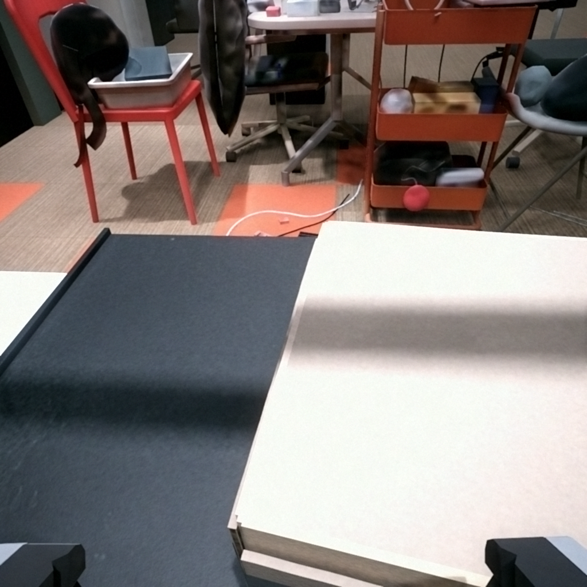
Q: How much further from the lens than pixel <559, 347> is pixel <370, 22> in inches? Leave out the unit.
A: 53.2
Q: please estimate depth for pixel <102, 529>
Answer in inches. Leave out the unit.
A: 9.0
Q: Depth ordering question: pixel <475, 28> in front of pixel <541, 409> relative to the camera?
A: No.
Q: What depth does the camera see pixel <147, 297> at in inches? Leave out the unit.
A: 14.7
Q: i need the depth for pixel <358, 206>
Answer in inches. Leave out the unit.
A: 74.6
